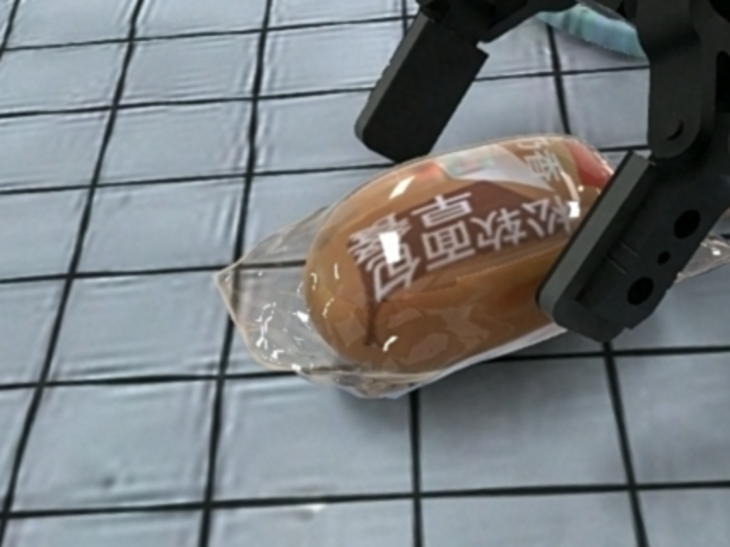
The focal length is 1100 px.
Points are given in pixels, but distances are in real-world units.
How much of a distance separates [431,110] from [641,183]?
0.09m

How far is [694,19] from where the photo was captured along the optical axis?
0.21 metres

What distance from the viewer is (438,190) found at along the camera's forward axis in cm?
25.8

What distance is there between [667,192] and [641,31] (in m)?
0.03

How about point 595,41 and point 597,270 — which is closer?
point 597,270

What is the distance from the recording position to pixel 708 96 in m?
0.21

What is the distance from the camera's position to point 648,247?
216mm

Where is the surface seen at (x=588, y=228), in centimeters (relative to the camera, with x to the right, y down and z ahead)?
(4.5, -0.9, 22.2)

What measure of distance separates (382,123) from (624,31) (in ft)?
0.33

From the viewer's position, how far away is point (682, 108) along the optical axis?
211 mm

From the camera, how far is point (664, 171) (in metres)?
0.22

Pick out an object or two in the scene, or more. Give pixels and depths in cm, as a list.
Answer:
- bread roll (426, 223): 25.0 cm

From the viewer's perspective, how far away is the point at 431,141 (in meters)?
0.30

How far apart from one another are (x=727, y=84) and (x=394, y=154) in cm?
9.9

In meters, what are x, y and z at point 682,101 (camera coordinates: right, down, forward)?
(0.061, -0.033, 0.212)

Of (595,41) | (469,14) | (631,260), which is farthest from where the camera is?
(595,41)

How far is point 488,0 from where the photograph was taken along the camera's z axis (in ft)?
0.97
